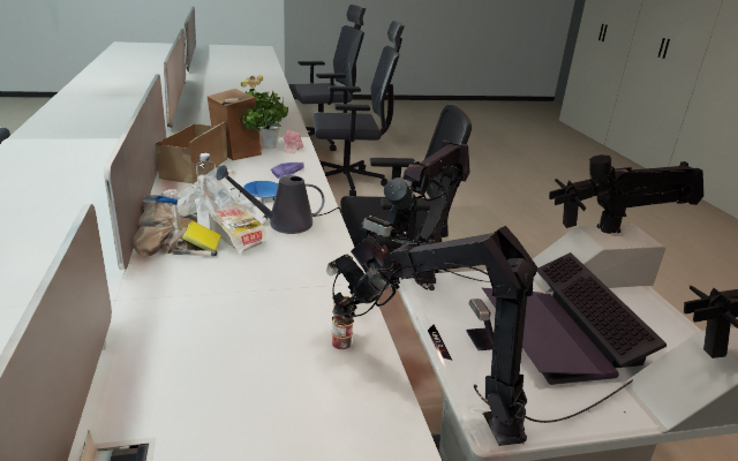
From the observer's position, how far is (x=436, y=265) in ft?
3.594

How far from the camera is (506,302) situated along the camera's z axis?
101.8cm

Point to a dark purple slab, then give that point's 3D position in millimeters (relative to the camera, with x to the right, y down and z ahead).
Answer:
[542,338], at (439, 273, 1403)

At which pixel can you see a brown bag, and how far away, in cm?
(142, 242), 166.9 cm

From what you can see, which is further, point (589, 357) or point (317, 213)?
point (317, 213)

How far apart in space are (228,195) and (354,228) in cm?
97.2

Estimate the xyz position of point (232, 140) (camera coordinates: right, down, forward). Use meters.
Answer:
(-0.604, -0.400, 2.451)

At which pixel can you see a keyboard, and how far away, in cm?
(594,315), 144.8 cm

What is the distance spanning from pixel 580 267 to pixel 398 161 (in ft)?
5.068

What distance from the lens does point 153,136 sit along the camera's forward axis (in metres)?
2.214

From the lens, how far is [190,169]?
2203 mm

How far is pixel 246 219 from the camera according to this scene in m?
1.774

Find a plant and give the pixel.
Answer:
(262, 120)

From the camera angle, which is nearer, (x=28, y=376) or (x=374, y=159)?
(x=28, y=376)

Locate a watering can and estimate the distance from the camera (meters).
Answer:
(290, 220), 1.878 meters

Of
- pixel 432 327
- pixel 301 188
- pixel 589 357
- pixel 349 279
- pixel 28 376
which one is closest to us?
pixel 28 376

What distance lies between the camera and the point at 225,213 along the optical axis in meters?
1.780

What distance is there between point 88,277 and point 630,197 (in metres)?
1.502

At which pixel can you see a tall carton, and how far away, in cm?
(218,104), 242.6 cm

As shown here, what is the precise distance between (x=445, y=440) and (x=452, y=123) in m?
1.593

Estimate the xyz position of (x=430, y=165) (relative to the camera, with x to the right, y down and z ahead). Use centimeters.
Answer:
(16.3, -17.2, 146.7)

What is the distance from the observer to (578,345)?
1409 mm

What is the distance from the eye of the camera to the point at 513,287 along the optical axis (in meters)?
0.969
